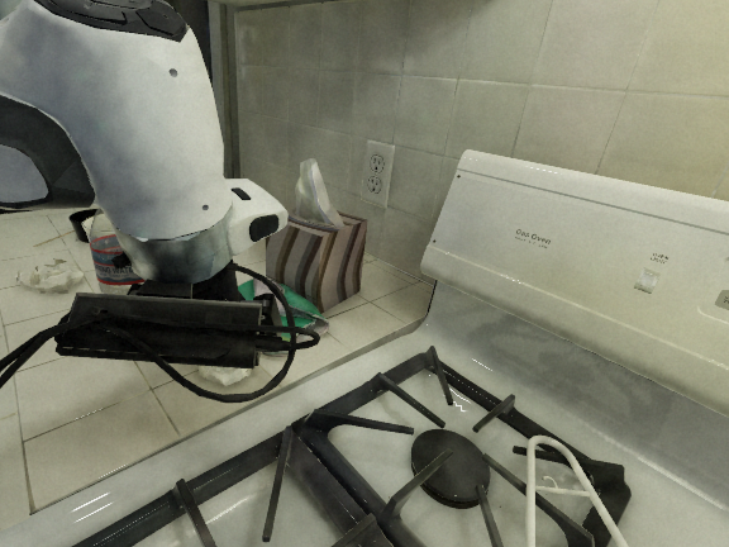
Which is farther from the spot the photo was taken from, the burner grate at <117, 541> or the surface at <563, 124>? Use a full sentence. Of the burner grate at <117, 541> and the surface at <563, 124>, the more remote from the camera is the surface at <563, 124>.
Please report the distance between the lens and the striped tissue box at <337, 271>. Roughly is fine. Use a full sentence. The striped tissue box at <337, 271> has a depth from the camera of 58 centimeters.
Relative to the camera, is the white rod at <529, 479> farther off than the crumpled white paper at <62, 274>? no
